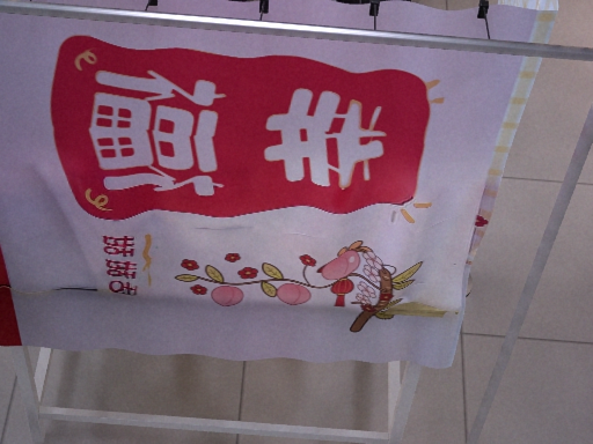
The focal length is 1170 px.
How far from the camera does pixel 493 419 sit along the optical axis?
3130 millimetres

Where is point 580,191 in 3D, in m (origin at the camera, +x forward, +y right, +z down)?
(3.660, 0.888, -0.096)

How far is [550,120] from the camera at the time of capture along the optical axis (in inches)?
151.38

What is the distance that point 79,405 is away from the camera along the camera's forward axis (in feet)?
10.094

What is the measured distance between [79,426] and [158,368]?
26.3 centimetres

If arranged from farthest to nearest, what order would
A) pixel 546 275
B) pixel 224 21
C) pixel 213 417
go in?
pixel 546 275 > pixel 213 417 > pixel 224 21

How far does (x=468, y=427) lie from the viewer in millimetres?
3110

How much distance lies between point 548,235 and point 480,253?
145.5 cm

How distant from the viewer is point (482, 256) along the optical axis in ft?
11.397

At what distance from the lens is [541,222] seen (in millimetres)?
3570

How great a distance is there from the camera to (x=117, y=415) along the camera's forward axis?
290.2cm

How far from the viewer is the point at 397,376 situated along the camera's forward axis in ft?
9.924

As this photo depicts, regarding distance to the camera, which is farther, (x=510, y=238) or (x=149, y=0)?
(x=510, y=238)

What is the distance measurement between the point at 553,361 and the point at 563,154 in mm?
796

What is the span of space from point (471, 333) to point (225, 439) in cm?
76.8

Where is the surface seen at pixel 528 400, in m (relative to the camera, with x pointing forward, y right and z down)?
(3.173, 0.629, 0.484)

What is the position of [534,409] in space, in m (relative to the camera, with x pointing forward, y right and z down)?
(3.156, 0.641, 0.507)

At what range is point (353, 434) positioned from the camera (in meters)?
2.912

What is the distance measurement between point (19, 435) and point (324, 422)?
0.792 meters

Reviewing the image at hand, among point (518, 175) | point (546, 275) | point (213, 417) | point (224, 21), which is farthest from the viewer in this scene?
point (518, 175)

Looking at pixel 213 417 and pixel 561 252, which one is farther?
pixel 561 252

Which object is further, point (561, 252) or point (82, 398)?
point (561, 252)

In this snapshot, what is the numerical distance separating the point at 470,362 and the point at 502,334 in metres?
0.137
